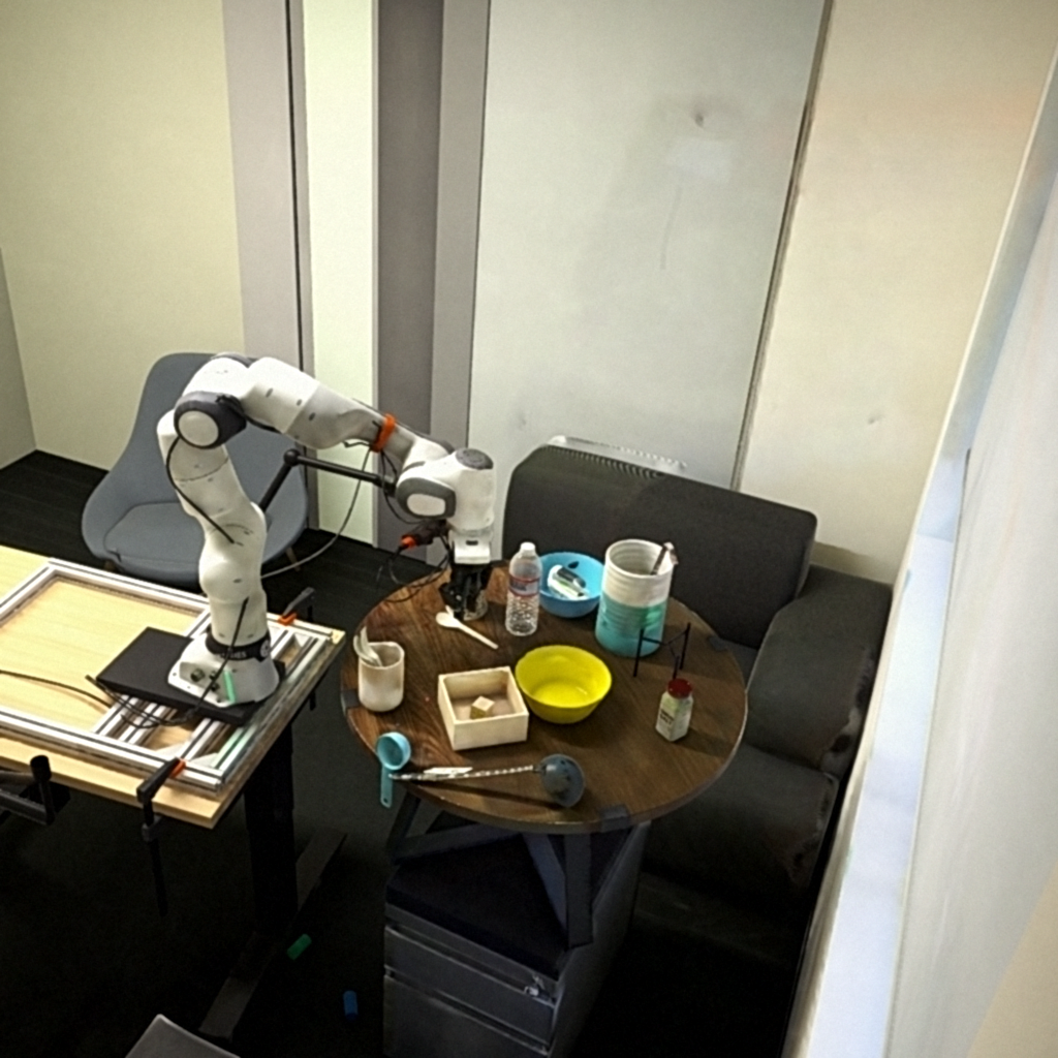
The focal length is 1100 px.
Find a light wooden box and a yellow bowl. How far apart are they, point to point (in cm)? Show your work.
Light wooden box: pixel (461, 699), depth: about 201.2 cm
Yellow bowl: pixel (552, 670), depth: about 207.1 cm
Gap in the image plane: about 17.4 cm
Depth gap = 207.1 - 201.2 = 5.9 cm
Straight-line distance = sqrt(gap in the image plane^2 + depth gap^2) = sqrt(17.4^2 + 5.9^2) = 18.4 cm
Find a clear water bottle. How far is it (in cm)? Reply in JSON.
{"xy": [516, 610], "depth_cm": 216.0}
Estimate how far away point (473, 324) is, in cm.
367.4
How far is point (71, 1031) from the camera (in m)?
2.502
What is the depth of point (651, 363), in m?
3.496
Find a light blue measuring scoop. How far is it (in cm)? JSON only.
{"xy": [386, 749], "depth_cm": 187.8}
